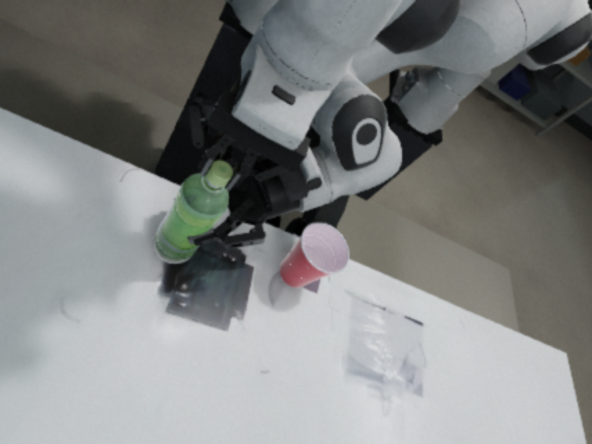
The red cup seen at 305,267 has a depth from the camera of 73 cm.
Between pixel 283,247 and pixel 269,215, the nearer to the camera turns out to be pixel 269,215.
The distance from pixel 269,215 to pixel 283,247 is 19 cm.
